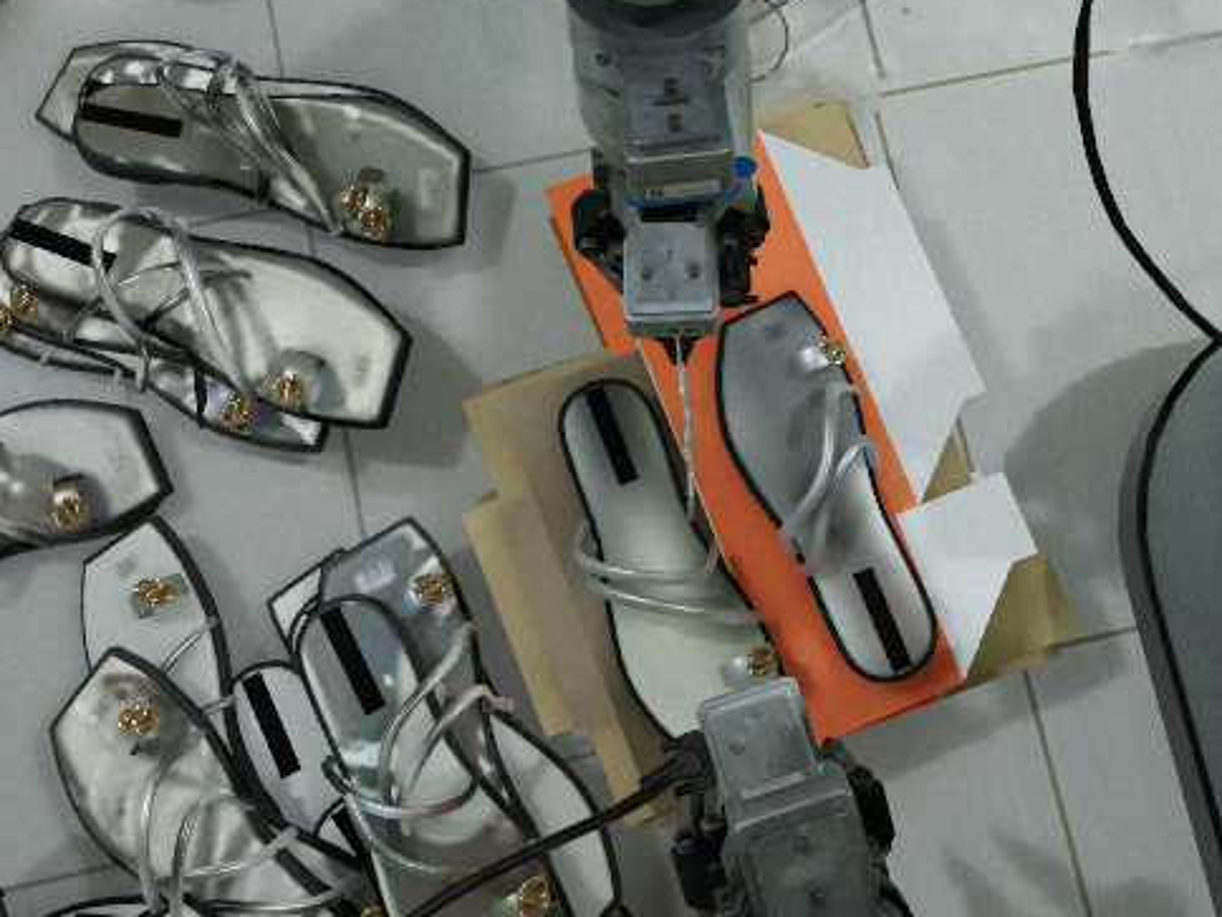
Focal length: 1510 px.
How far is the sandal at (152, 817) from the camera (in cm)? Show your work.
Physical size ≈ 9.4 cm
Edge pixels: (104, 853), (234, 758)
Size in pixels = sqrt((234 - 104)^2 + (853 - 758)^2) = 161 px
Depth = focal length * physical size / size in pixels = 1510 * 9.4 / 161 = 88.2 cm
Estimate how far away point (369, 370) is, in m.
0.932
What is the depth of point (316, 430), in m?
0.951
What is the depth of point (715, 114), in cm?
57.1
